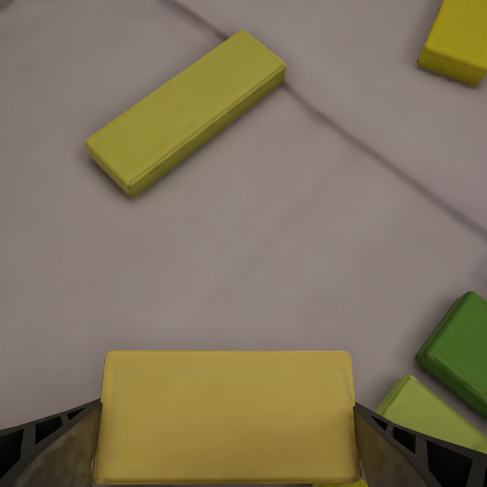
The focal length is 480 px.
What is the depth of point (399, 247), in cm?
19.1
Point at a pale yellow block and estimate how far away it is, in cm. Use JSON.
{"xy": [143, 440], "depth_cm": 10.9}
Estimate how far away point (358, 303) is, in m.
0.182
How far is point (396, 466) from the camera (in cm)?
8.5
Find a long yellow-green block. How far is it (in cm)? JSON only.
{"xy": [186, 109], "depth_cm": 20.0}
